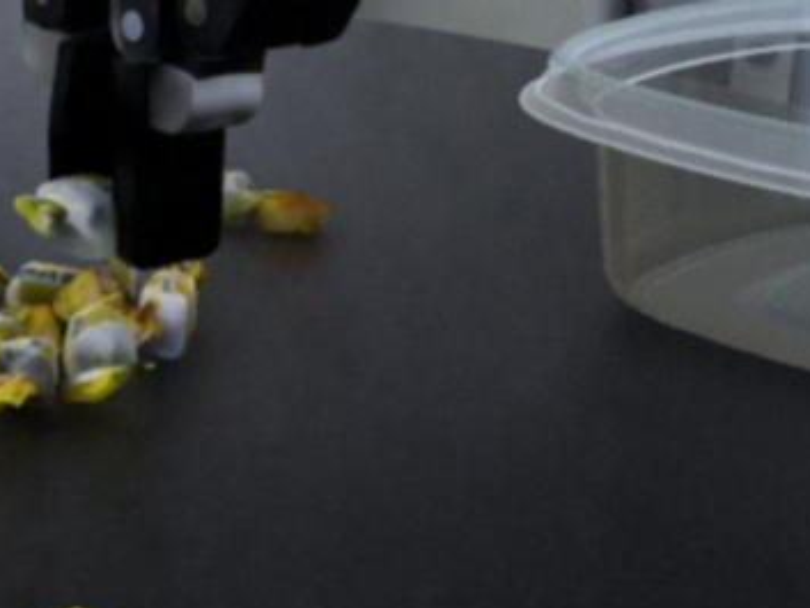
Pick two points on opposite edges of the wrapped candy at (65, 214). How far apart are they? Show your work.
Real size ≈ 1.3 cm
Edges: (65, 178), (65, 251)
Size in pixels = 251 - 178 = 73 px
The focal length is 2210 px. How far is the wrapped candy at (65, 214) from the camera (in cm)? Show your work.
Distance = focal length * real size / size in pixels = 2210 * 1.3 / 73 = 39.4 cm
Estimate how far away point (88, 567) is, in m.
0.405
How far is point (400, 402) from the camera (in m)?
0.487
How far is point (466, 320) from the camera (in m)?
0.540
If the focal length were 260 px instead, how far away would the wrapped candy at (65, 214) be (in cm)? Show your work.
Distance = focal length * real size / size in pixels = 260 * 1.3 / 73 = 4.6 cm
